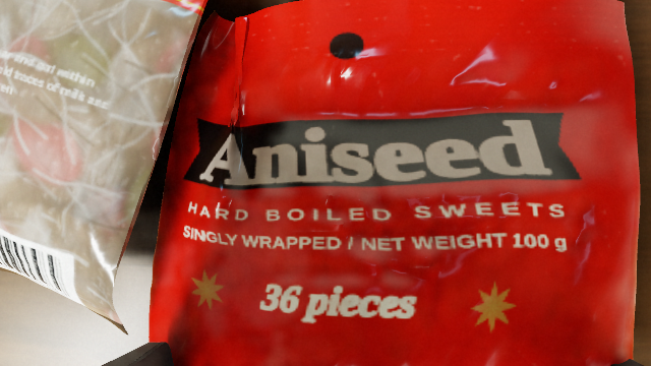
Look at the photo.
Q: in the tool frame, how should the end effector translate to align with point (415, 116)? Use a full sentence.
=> Relative to where the gripper currently aims, point (415, 116) lies 0.8 centimeters to the right and 4.9 centimeters up.
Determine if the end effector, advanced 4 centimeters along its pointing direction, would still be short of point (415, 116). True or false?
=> False
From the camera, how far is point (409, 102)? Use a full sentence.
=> The distance between the lens and point (409, 102) is 8.9 centimeters.
